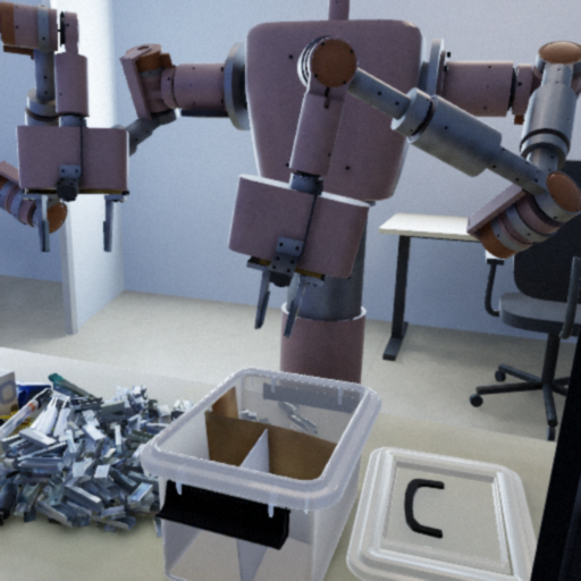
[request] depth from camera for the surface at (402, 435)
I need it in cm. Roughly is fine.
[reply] 81
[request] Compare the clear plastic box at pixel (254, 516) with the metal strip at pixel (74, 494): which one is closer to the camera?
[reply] clear plastic box
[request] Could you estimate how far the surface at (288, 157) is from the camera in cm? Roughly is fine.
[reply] 104
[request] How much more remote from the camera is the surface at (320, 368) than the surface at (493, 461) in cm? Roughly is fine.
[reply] 39
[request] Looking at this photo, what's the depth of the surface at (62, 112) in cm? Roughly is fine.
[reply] 80
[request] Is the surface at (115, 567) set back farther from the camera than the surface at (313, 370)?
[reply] No.
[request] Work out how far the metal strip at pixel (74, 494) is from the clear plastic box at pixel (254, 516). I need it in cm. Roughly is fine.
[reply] 26
